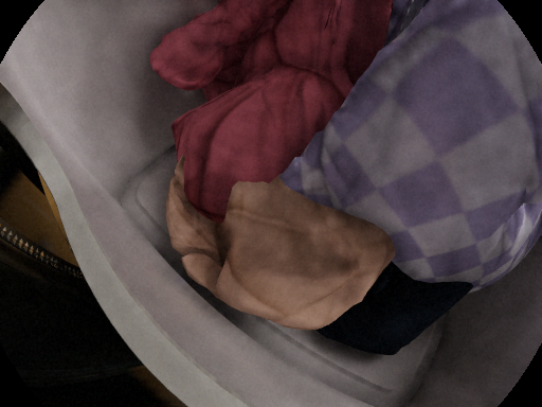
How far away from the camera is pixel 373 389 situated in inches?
3.09

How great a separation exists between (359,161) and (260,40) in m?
0.100

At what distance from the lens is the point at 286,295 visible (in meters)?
0.061

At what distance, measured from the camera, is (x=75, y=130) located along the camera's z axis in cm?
8.5

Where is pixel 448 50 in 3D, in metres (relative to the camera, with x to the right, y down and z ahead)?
(0.028, -0.024, 0.018)

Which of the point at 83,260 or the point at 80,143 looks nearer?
the point at 83,260

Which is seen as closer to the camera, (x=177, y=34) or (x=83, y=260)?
(x=83, y=260)

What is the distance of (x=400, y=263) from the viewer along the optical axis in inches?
2.36

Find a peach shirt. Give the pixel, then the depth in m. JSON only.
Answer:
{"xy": [277, 242], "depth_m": 0.073}

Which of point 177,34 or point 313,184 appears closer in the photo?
point 313,184

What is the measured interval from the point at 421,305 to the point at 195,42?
0.179 m

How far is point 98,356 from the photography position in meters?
0.167

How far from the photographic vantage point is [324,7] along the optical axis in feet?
0.213

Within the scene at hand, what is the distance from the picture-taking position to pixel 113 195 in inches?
5.00

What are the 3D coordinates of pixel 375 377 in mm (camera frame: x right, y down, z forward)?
(61, 101, 81)

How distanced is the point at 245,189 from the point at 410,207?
0.057 meters

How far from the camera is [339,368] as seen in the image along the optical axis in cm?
8.7

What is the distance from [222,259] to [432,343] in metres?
0.151
